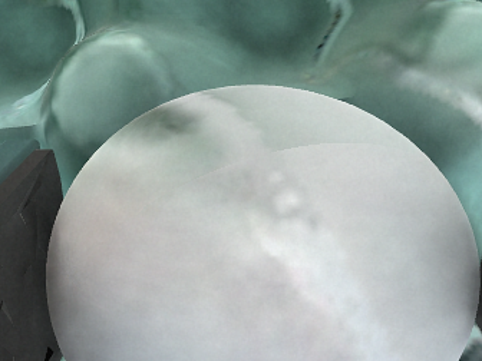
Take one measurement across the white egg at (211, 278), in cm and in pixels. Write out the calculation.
Real size ≈ 4.4 cm
Opposite edges: (46, 278), (480, 278)
Size in the image = 480 - 46 = 434 px
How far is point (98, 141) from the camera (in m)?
0.087
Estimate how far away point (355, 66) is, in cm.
9.9
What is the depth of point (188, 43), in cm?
10.1
